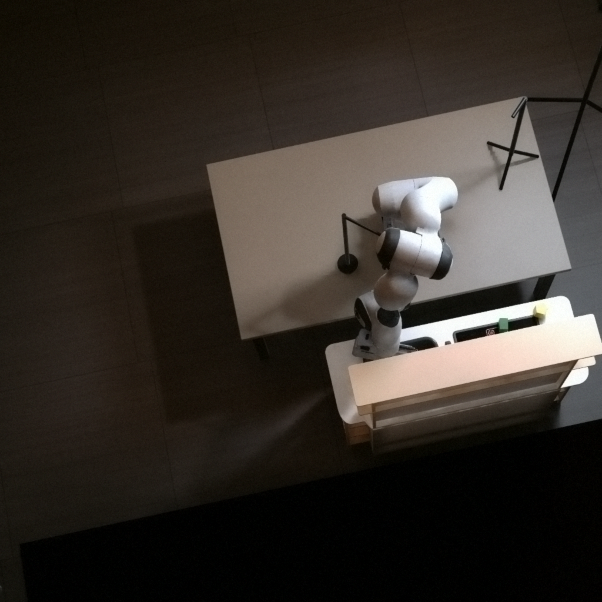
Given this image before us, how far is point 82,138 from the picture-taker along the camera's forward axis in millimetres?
5087

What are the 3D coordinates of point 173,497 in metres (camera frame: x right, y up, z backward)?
(-0.453, -0.696, -4.691)

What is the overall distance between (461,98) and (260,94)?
30.35 inches

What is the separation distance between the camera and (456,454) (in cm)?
466.9

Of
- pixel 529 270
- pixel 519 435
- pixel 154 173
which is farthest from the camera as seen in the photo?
pixel 154 173

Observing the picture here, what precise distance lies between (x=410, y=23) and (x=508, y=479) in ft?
5.897

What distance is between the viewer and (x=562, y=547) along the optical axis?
4561 mm

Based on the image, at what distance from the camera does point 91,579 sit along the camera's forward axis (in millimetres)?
4624

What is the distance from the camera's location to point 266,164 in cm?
454.5

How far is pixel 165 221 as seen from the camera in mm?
4975

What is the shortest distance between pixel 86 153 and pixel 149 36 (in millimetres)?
538

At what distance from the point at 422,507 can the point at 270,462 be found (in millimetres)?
561

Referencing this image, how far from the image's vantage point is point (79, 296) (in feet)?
16.126

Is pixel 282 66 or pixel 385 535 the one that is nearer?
pixel 385 535

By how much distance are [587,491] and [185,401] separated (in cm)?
145.4

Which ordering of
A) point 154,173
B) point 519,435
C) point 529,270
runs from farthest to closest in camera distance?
point 154,173
point 519,435
point 529,270

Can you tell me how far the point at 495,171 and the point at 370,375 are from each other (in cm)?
105.8

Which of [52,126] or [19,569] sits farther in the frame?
[52,126]

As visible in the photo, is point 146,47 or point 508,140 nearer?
point 508,140

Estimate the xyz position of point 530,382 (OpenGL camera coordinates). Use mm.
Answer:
(704, -250, -4063)

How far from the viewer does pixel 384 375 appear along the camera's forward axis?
3.793 m

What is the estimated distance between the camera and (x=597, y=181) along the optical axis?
491.9cm

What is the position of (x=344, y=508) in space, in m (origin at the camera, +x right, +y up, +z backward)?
(0.151, -0.728, -4.640)
